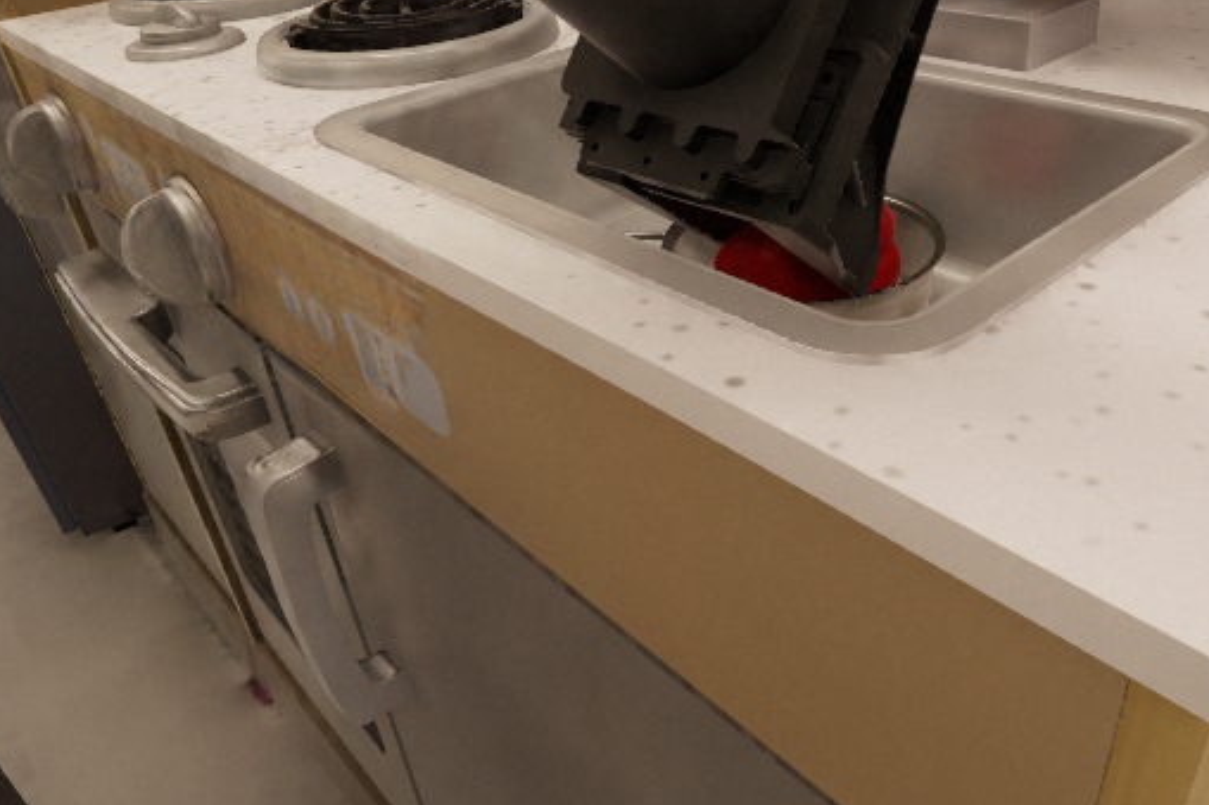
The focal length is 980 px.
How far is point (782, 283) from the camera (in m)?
0.301
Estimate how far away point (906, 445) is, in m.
0.171
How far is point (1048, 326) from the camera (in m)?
0.202
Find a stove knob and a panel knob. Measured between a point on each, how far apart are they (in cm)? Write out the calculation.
Stove knob: at (172, 22), depth ≈ 45.9 cm
Panel knob: at (172, 226), depth ≈ 41.0 cm
Gap in the image plane ≈ 10.7 cm
Depth gap = 45.9 - 41.0 = 4.9 cm
Straight-line distance = √(gap in the image plane² + depth gap²) = √(10.7² + 4.9²) = 11.8 cm
